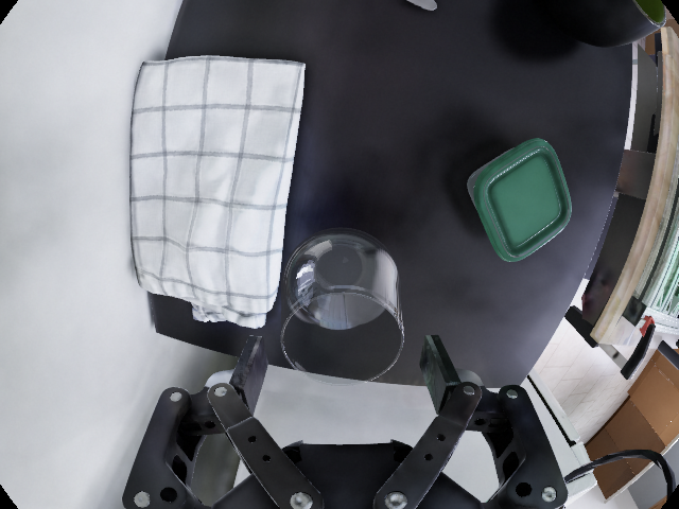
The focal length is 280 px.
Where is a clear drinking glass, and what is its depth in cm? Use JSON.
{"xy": [360, 285], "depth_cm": 14.4}
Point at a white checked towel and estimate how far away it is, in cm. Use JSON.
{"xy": [196, 165], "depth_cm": 20.2}
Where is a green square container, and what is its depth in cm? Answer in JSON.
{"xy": [521, 202], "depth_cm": 19.2}
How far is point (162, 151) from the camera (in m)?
0.20
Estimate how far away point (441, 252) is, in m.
0.25
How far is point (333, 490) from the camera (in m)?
0.06
